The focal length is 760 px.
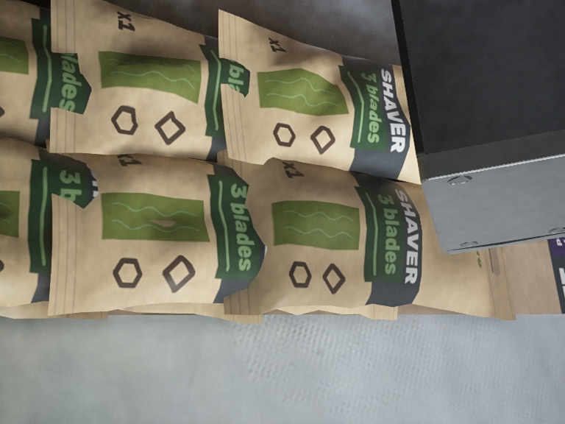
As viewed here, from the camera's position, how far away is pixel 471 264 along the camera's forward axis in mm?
333

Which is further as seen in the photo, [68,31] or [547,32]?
[68,31]

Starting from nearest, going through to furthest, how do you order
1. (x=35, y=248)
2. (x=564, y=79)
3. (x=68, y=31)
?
(x=564, y=79) → (x=35, y=248) → (x=68, y=31)

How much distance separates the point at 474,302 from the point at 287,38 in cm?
14.1

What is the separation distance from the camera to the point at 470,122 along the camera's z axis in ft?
0.555

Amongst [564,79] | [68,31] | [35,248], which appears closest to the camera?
[564,79]

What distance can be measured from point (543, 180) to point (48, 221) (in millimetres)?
161

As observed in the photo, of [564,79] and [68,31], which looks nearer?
[564,79]

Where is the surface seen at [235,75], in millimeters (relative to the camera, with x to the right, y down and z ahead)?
(-19, -54, 301)

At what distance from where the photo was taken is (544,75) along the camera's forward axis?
168 mm

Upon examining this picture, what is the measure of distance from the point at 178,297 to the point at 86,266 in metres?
0.034

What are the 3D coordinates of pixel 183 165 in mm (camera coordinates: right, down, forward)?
(-37, -17, 283)

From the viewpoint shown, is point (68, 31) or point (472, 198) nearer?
point (472, 198)

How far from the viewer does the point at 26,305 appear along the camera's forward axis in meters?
0.256

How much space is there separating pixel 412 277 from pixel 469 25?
15.6cm

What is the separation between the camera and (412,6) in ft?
0.592

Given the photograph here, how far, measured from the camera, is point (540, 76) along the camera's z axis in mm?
168

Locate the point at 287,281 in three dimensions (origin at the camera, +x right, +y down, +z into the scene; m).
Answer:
(0.002, 0.026, 0.281)

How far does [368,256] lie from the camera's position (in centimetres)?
30.4

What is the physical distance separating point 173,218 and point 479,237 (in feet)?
0.363

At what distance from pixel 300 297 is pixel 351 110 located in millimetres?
84

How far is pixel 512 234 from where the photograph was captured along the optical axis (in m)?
0.222

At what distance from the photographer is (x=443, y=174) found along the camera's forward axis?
6.60 inches
